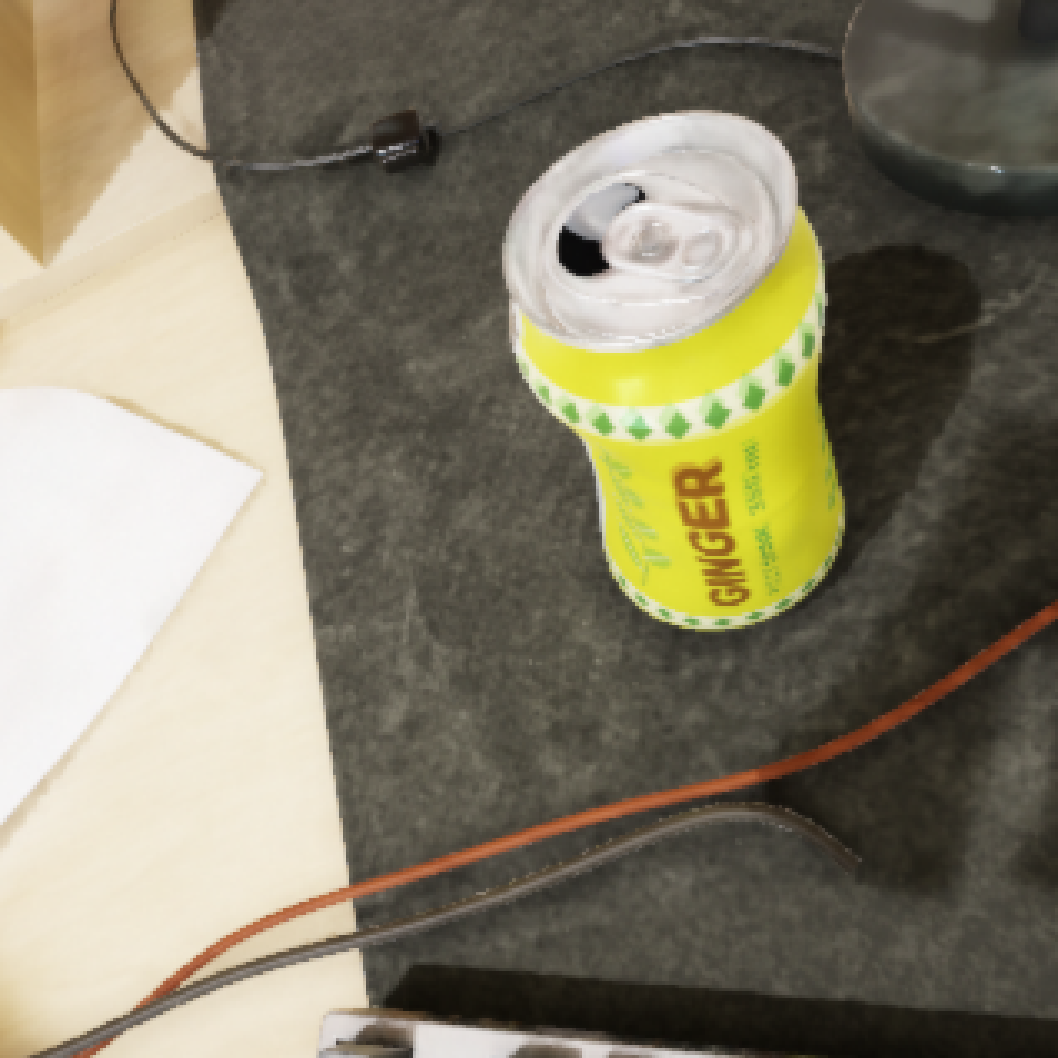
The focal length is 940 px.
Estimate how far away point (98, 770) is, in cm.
30.1
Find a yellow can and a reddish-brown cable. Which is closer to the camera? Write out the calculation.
Yellow can: pixel (700, 341), depth ≈ 16.1 cm
Reddish-brown cable: pixel (983, 660), depth ≈ 23.3 cm
Depths: 16.1 < 23.3
Closer: yellow can
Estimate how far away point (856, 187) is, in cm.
31.4
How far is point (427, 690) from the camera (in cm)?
27.7
